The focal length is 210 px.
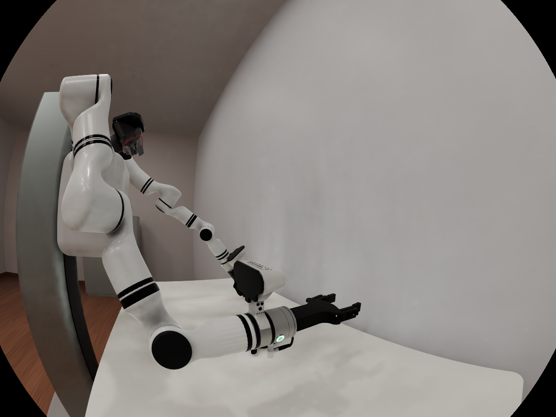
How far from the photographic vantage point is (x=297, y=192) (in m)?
0.89

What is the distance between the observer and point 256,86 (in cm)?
137.2

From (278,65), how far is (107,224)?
4.178 ft

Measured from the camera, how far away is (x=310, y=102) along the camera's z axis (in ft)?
2.71

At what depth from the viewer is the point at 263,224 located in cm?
115.1

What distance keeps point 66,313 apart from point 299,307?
59.1 cm

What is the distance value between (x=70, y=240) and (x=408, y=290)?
2.746ft

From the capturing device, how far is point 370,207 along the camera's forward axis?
1.874 ft

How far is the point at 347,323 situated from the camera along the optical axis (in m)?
0.60

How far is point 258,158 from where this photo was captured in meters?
1.25

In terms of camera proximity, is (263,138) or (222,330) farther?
(263,138)

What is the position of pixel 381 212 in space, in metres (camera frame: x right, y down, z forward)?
(0.286, 0.011, 0.537)

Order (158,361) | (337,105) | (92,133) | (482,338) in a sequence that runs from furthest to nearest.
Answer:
1. (337,105)
2. (482,338)
3. (92,133)
4. (158,361)

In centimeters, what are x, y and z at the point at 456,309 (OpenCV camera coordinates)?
(40.3, 22.4, 31.8)

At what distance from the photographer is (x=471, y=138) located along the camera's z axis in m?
0.31

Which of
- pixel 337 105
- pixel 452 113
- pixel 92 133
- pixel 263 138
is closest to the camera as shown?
pixel 92 133

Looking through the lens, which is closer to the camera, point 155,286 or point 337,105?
point 155,286

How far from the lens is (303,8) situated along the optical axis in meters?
0.87

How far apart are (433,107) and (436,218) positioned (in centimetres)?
27.7

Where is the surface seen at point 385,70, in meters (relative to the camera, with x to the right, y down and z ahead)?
(0.331, -0.428, 0.501)

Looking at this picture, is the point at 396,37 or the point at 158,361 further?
the point at 396,37

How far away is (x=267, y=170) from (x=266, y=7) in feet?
4.52

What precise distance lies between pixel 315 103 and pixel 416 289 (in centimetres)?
76.4
